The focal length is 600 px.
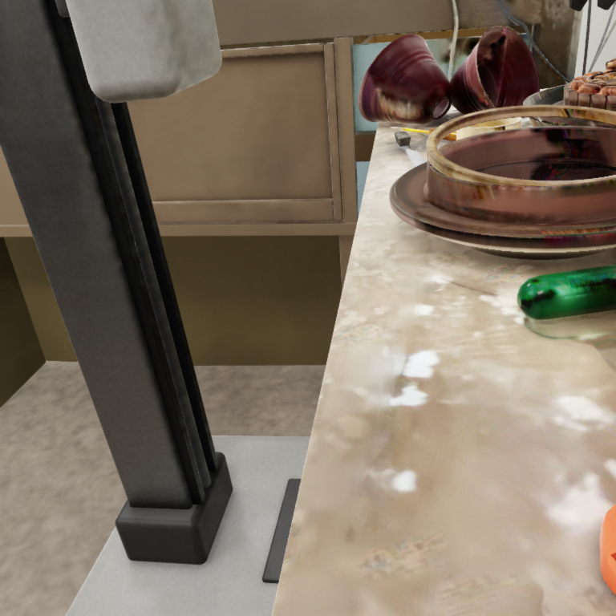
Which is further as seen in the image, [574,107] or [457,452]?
[574,107]

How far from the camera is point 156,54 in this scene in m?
0.537

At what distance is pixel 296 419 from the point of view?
1.492 metres

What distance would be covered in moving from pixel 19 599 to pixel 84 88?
97.6 centimetres

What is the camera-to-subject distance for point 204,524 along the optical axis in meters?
0.880

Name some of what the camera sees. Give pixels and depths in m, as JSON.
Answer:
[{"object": "maroon cup", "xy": [384, 95], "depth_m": 0.719}, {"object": "green screwdriver", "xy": [558, 301], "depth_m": 0.286}, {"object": "brown motor housing", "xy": [496, 183], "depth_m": 0.337}, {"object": "grey toothbrush", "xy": [400, 139], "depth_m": 0.630}]

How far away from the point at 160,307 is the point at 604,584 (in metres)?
0.657

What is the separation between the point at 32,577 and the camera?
3.803 feet

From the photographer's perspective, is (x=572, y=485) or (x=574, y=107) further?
(x=574, y=107)

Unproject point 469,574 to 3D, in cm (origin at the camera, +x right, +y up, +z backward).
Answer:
(4.9, -8.0, -17.9)

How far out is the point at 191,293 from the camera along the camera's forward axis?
65.17 inches

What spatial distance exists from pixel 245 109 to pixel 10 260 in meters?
0.995

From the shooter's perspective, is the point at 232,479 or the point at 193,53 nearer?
the point at 193,53

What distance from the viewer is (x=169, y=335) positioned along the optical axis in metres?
0.784

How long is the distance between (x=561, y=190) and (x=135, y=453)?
0.689 meters

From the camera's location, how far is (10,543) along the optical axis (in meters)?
1.243

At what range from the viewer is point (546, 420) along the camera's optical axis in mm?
234

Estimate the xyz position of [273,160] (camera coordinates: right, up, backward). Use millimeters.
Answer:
(-64, 276, -1118)
